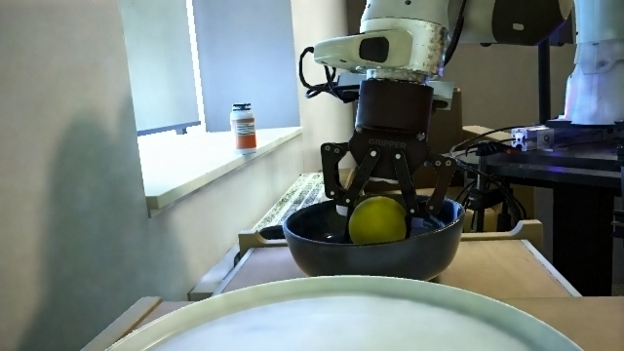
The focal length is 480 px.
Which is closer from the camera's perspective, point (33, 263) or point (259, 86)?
point (33, 263)

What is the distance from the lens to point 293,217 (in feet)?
1.758

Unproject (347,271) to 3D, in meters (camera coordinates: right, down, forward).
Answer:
(0.032, 0.086, 0.432)

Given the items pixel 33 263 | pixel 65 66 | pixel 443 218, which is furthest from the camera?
pixel 443 218

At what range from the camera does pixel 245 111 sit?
100.9 centimetres

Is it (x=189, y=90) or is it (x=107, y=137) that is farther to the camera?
(x=189, y=90)

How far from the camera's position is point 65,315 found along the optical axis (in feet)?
1.514

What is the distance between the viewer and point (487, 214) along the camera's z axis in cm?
174.4

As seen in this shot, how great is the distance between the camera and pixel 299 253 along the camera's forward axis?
461mm

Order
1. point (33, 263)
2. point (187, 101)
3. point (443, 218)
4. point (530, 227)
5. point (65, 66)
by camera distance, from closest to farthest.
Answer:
point (33, 263) → point (65, 66) → point (443, 218) → point (530, 227) → point (187, 101)

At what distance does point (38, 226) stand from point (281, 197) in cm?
97.1

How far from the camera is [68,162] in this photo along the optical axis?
1.564 ft

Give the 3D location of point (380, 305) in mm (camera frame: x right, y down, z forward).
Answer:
(48, 92, 340)

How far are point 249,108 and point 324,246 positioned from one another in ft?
2.088

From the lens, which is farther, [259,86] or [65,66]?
[259,86]

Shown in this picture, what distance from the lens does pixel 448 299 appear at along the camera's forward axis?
32.9 cm

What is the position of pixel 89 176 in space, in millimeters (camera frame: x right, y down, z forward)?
(-234, 2, 509)

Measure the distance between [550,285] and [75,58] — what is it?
52.1 cm

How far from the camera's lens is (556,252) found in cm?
88.1

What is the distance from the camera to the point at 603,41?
0.813 metres

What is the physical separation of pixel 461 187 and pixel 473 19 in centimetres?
174.1

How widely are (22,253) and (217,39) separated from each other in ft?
5.009

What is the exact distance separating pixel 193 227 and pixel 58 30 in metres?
0.382
